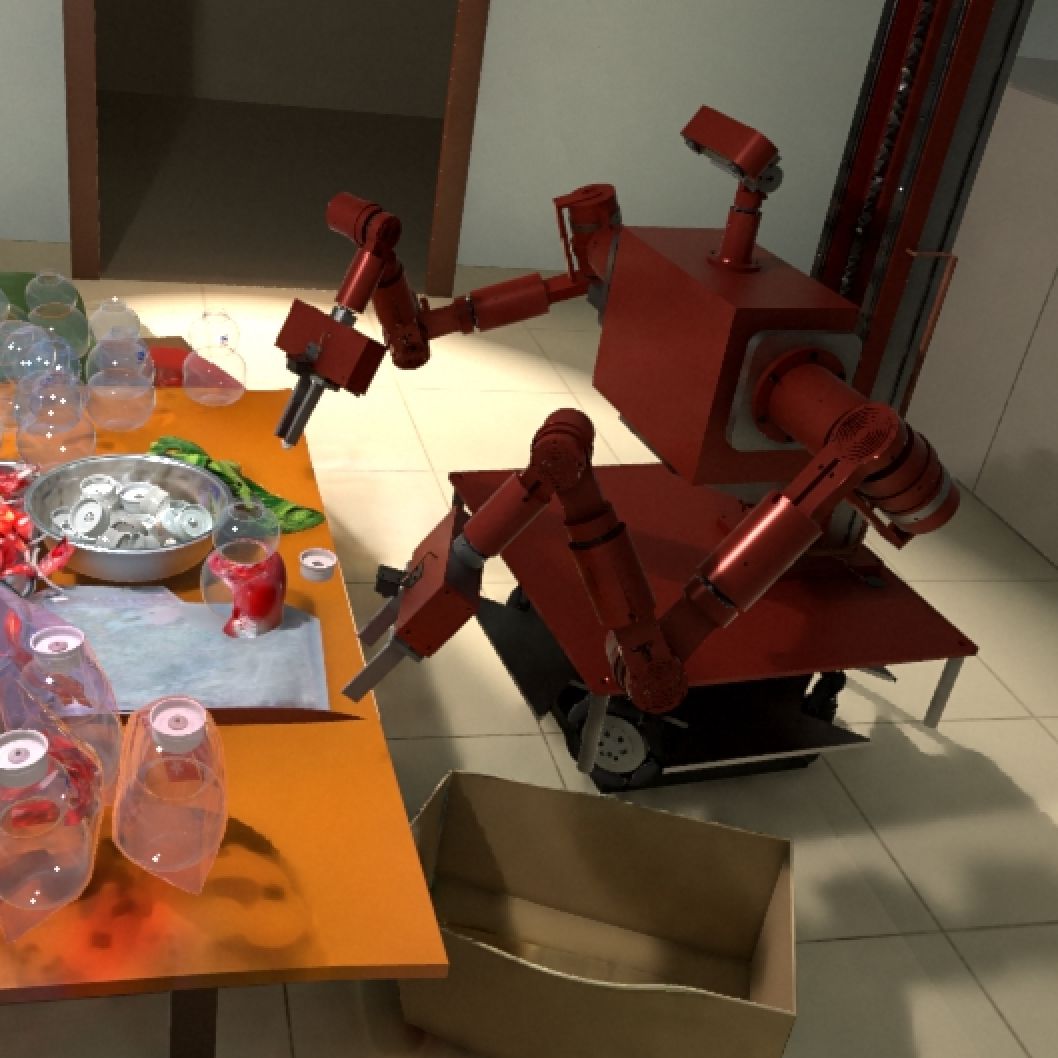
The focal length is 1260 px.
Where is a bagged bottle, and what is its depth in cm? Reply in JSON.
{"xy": [171, 797], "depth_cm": 102.1}
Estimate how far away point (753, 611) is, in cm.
167.6
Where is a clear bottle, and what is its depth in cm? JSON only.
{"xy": [13, 369], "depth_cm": 165.5}
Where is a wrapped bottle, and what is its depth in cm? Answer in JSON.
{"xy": [23, 783], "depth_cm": 98.4}
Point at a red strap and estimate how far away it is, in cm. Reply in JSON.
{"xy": [11, 519], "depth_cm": 149.4}
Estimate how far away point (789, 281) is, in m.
1.525
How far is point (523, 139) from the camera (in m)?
3.276
